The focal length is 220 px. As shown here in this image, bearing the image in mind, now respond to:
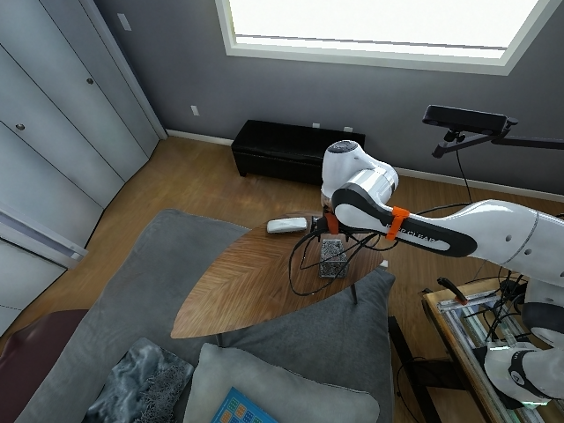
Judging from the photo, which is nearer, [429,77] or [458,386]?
[458,386]

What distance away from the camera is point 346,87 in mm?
1863

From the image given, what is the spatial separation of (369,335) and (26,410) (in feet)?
5.309

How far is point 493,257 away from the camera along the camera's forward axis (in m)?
0.386

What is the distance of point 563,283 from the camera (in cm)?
34.7

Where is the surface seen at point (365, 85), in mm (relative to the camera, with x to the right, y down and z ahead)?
(672, -1021, 1808)

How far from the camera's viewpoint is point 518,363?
67.4 centimetres

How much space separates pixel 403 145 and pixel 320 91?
37.00 inches

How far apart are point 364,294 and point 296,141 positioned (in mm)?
1435

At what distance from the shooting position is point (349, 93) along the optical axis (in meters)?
1.896

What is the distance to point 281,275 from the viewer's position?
813 mm

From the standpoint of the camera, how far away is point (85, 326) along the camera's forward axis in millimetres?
1195

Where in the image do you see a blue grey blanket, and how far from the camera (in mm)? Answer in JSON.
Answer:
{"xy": [149, 396], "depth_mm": 947}

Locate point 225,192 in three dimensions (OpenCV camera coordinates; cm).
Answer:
(-59.7, -19.9, 235.3)

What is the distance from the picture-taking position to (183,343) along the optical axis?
43.84 inches

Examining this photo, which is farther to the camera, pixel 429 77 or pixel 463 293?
pixel 429 77

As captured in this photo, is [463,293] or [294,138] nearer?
[463,293]

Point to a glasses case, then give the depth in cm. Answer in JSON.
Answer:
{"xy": [280, 224], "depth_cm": 91.5}

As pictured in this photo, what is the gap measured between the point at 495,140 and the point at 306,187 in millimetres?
1693
